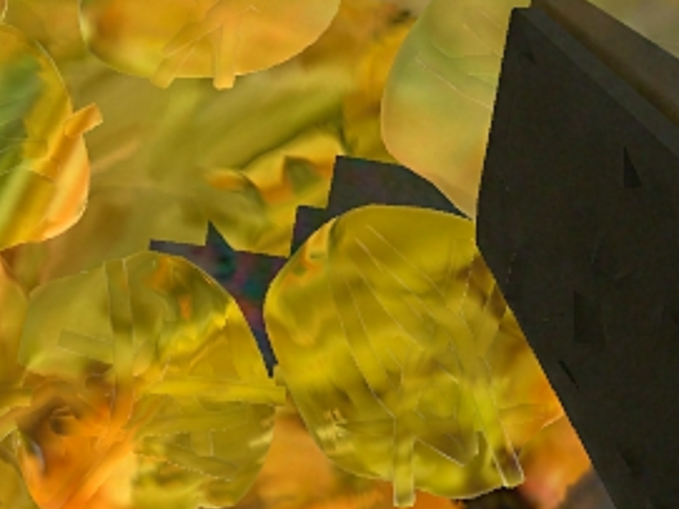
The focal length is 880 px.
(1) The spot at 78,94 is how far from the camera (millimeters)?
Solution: 155 millimeters.
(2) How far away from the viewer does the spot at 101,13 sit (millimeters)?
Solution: 133 millimeters.
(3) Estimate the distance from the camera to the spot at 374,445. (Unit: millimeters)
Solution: 166 millimeters.
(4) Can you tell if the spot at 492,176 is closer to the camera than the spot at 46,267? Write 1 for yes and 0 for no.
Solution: 1
